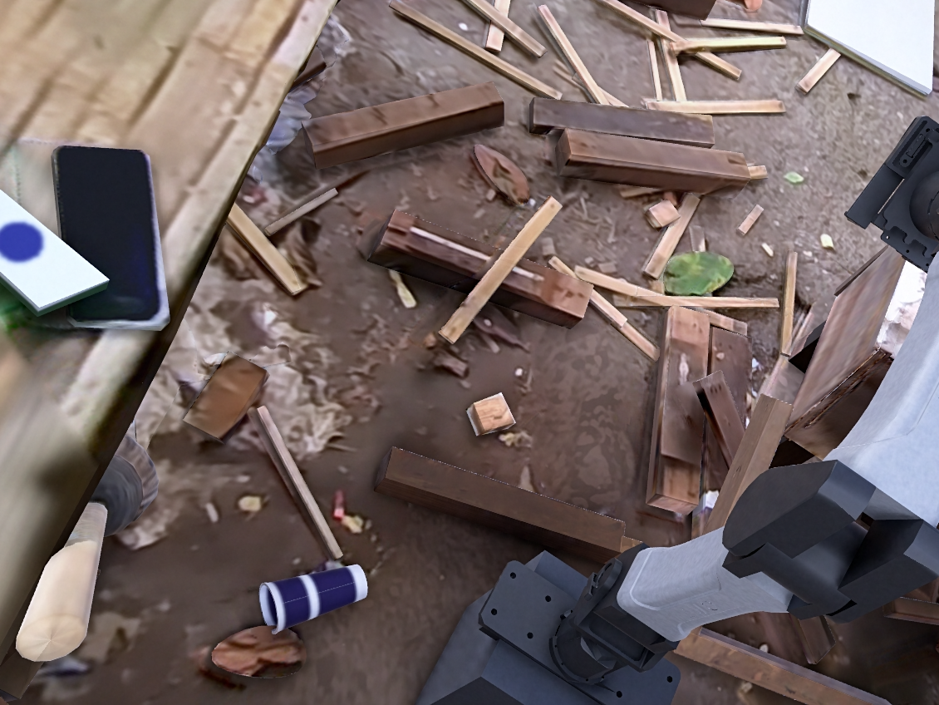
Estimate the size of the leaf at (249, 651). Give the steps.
True size: about 9.6 cm
Opposite edges: (212, 651), (305, 651)
Apparent size = 305 - 212 = 93 px
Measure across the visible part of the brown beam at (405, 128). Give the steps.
True size: about 6.5 cm
Opposite edges: (399, 100), (410, 147)
Apparent size = sqrt((410 - 399)^2 + (147 - 100)^2) = 48 px
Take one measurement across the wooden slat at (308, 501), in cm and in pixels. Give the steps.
True size: about 19.6 cm
Opposite edges: (259, 407), (338, 558)
Apparent size = sqrt((338 - 259)^2 + (558 - 407)^2) = 170 px
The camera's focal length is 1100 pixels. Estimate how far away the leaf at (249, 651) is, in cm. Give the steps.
Distance from the camera = focal length * true size / apparent size = 1100 * 9.6 / 93 = 113.5 cm
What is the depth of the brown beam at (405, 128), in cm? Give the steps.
Distance from the camera = focal length * true size / apparent size = 1100 * 6.5 / 48 = 149.0 cm
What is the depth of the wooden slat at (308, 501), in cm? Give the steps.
Distance from the camera = focal length * true size / apparent size = 1100 * 19.6 / 170 = 126.8 cm
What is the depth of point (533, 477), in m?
1.389
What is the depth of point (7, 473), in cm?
72.0
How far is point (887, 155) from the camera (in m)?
1.937
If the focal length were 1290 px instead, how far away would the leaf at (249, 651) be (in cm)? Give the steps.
Distance from the camera = focal length * true size / apparent size = 1290 * 9.6 / 93 = 133.2 cm
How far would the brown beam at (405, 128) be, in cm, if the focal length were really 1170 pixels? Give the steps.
Distance from the camera = focal length * true size / apparent size = 1170 * 6.5 / 48 = 158.4 cm
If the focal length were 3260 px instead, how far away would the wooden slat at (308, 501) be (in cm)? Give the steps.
Distance from the camera = focal length * true size / apparent size = 3260 * 19.6 / 170 = 375.9 cm
